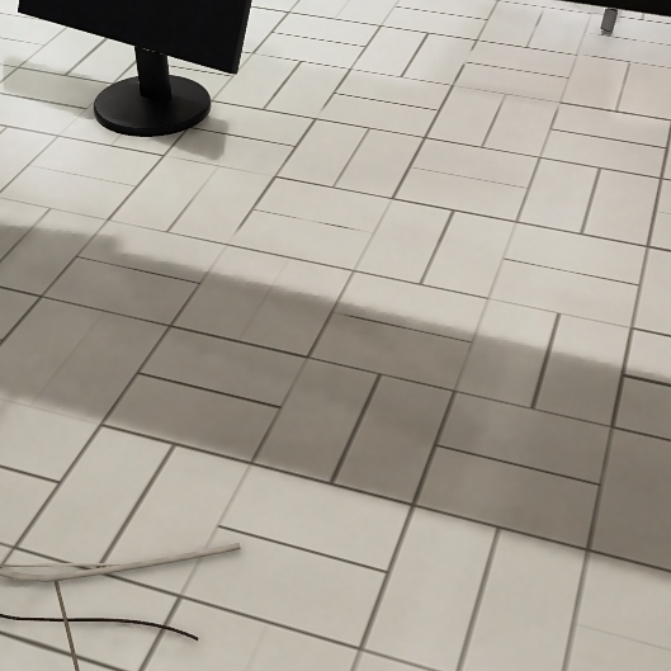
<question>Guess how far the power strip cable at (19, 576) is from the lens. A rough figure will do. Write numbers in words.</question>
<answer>Four feet.</answer>
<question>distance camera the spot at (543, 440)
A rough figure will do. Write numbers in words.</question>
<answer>Four feet.</answer>
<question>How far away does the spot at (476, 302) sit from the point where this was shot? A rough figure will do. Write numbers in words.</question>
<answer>Five feet.</answer>
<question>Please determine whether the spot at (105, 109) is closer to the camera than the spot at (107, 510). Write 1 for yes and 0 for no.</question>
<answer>0</answer>
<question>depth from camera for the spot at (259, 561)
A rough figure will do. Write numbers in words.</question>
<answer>Four feet.</answer>
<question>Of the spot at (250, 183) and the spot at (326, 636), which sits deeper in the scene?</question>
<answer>The spot at (250, 183).</answer>
